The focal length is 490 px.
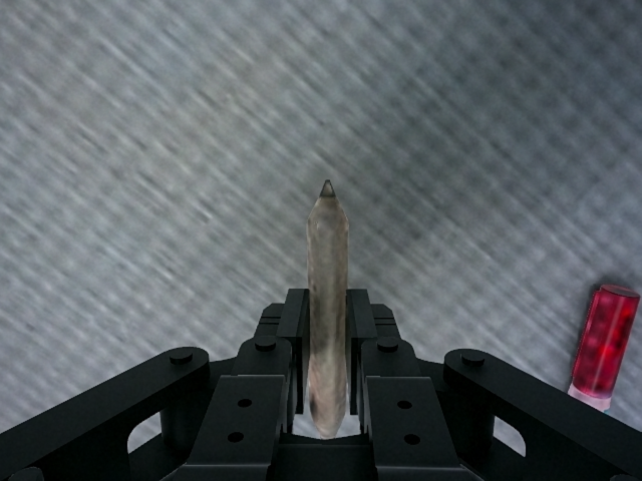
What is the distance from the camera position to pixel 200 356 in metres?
0.110

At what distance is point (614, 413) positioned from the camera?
225 millimetres

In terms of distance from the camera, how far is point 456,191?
200 mm

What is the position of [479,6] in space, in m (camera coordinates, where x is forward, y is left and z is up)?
(0.182, -0.059, 0.087)

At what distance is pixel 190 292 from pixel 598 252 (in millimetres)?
174

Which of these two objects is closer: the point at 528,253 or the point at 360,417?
the point at 360,417

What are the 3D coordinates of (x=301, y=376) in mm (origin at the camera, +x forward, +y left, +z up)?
(124, 5, -34)

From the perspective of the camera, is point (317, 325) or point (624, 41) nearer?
point (317, 325)

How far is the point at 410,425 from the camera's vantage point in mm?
78

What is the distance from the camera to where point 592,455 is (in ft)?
0.260

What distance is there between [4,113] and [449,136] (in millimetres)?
177

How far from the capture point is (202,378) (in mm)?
107

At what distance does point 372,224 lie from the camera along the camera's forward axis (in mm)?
204

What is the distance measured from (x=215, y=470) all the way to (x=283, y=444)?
0.066 feet

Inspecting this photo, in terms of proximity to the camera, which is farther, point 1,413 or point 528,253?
point 1,413

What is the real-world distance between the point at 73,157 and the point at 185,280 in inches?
2.63

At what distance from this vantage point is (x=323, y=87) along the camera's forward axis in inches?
7.50

